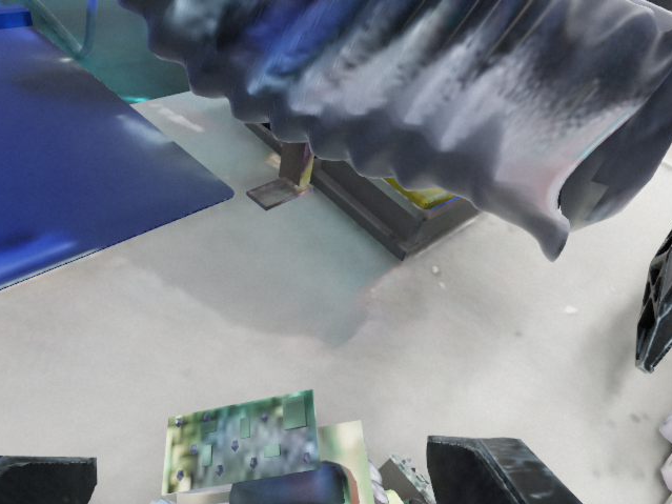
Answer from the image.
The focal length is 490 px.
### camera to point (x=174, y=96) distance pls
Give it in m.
About 0.318 metres

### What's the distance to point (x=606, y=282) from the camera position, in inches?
About 9.9 inches

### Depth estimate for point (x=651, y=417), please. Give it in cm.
About 19.4 centimetres

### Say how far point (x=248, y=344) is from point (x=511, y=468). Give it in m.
About 0.133 metres

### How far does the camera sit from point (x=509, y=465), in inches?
About 2.5 inches

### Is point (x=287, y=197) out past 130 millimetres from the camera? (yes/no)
Yes

